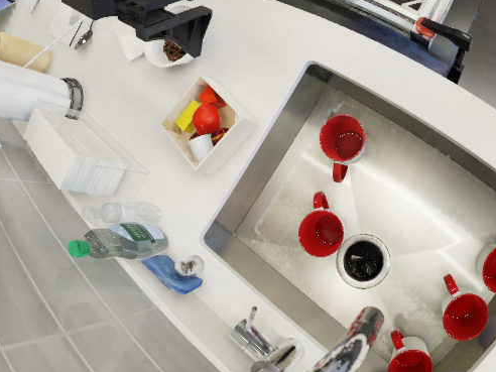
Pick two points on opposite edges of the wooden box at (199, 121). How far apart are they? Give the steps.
Physical size ≈ 14.6 cm
Opposite edges: (177, 101), (233, 152)
Size in the image = sqrt((233 - 177)^2 + (152 - 101)^2) = 76 px
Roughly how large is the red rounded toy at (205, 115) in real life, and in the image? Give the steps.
Physical size ≈ 5.5 cm
Opposite edges: (200, 105), (213, 132)
Size in the image = sqrt((213 - 200)^2 + (132 - 105)^2) = 30 px
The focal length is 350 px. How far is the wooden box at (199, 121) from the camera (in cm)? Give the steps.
Depth = focal length * physical size / size in the image = 350 * 14.6 / 76 = 67.2 cm
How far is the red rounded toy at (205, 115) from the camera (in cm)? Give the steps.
Depth = focal length * physical size / size in the image = 350 * 5.5 / 30 = 64.2 cm
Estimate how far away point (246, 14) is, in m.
0.67
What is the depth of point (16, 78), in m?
0.76
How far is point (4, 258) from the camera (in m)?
0.48
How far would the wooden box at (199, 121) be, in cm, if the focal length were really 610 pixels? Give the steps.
Depth = focal length * physical size / size in the image = 610 * 14.6 / 76 = 117.2 cm
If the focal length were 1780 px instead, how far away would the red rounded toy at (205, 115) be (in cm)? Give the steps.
Depth = focal length * physical size / size in the image = 1780 * 5.5 / 30 = 326.3 cm
